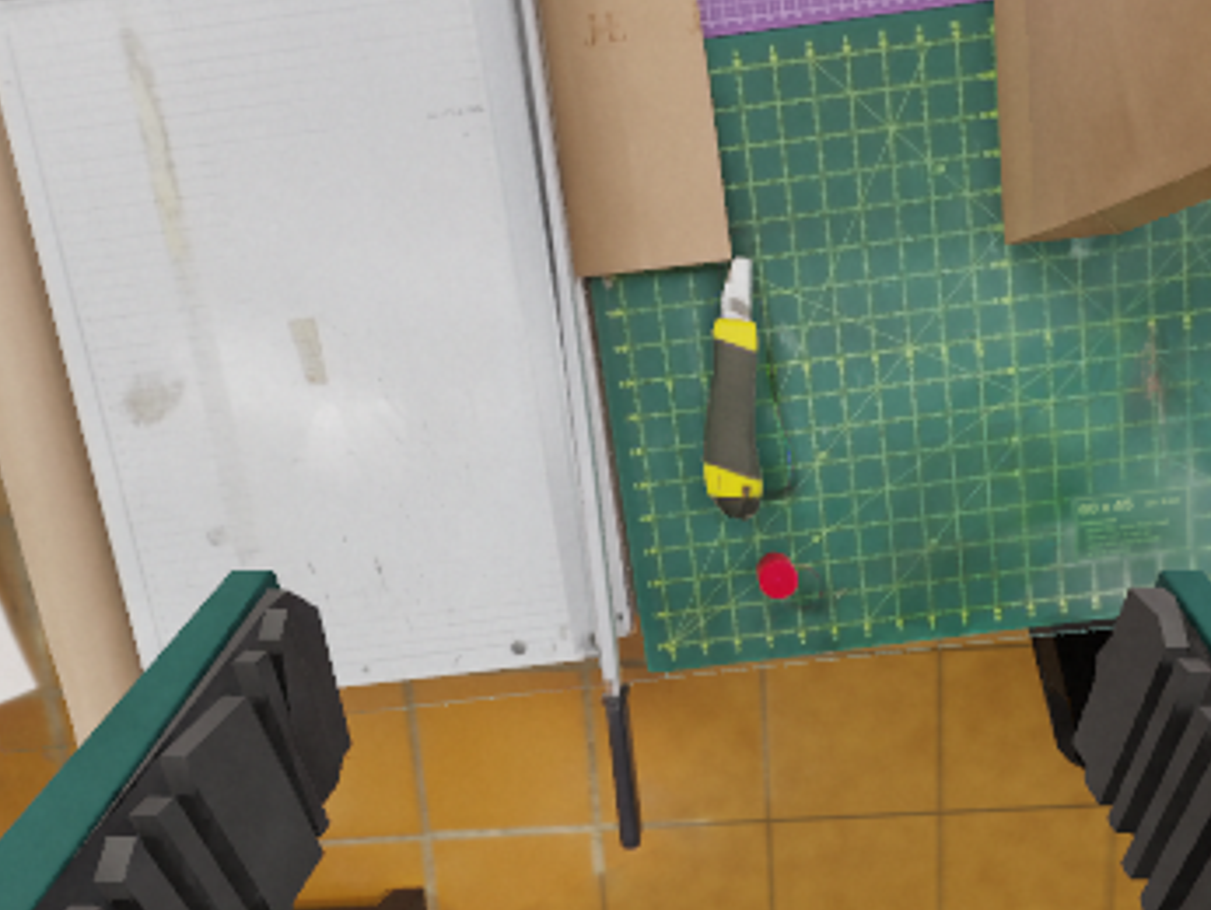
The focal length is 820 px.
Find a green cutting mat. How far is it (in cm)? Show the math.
Location: (1142, 442)
Endpoints: (932, 7), (1008, 629)
Size in pixels = sqrt((1008 - 932)**2 + (629 - 7)**2) = 627 px
Actual size ~ 45.0 cm
Depth = focal length * actual size / size in pixels = 820 * 45.0 / 627 = 58.9 cm
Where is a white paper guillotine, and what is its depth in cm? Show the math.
Location: (299, 225)
Endpoints: (73, 394), (576, 320)
Size in pixels = sqrt((576 - 73)**2 + (394 - 320)**2) = 508 px
Actual size ~ 35.7 cm
Depth = focal length * actual size / size in pixels = 820 * 35.7 / 508 = 57.6 cm
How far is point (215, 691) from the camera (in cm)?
6.7
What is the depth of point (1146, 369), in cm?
60.4
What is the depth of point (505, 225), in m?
0.545
